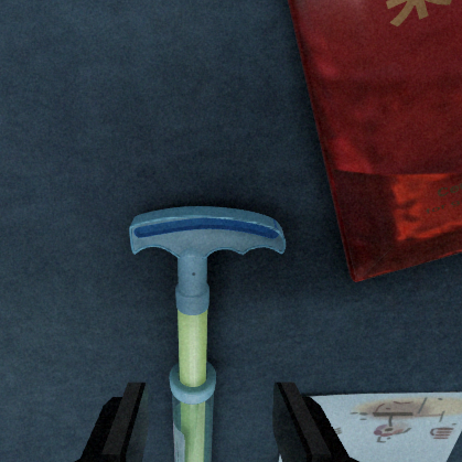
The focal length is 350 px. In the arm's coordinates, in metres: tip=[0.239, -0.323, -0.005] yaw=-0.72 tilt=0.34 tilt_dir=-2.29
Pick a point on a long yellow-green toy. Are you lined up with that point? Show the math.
Long yellow-green toy: at (243, 233)
Going straight down, the gripper lands at: (206, 293)
Gap right in the image ≈ 0.017 m
Gap up in the image ≈ 0.039 m
Image right, in the arm's axes = (cos(yaw), sin(yaw)) = (cos(-0.72), sin(-0.72)) = (0.752, -0.659)
Image up, in the arm's axes = (-sin(yaw), cos(yaw)) = (0.659, 0.752)
Move = gap right × image right + gap up × image up = 0.017 × (0.752, -0.659) + 0.039 × (0.659, 0.752) = (0.038, 0.018) m
New position = tip + move = (0.239, -0.323) + (0.038, 0.018) = (0.277, -0.305) m
Length of the move = √(0.038² + 0.018²) = 0.042 m
Lined up (within 0.02 m)? 0.042 ≥ 0.02, so no
